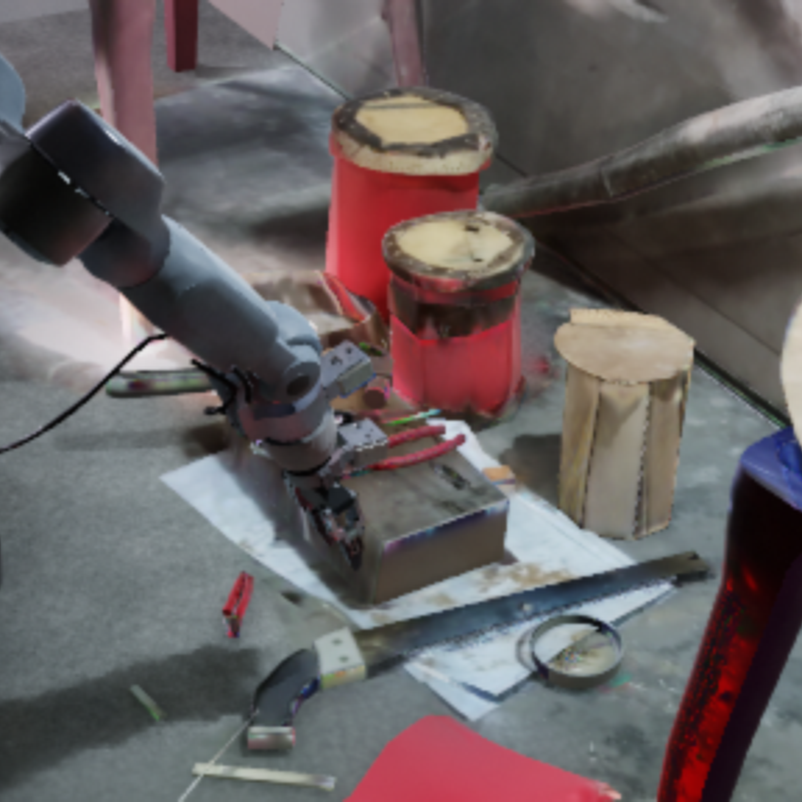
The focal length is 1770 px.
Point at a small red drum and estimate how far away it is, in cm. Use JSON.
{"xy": [438, 302], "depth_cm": 224.0}
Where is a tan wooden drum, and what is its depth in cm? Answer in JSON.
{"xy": [619, 430], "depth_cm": 210.0}
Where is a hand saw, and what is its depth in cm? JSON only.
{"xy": [346, 653], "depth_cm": 193.3}
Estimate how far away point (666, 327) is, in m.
2.160
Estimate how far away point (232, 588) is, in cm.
203.2
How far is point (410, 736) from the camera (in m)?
1.852
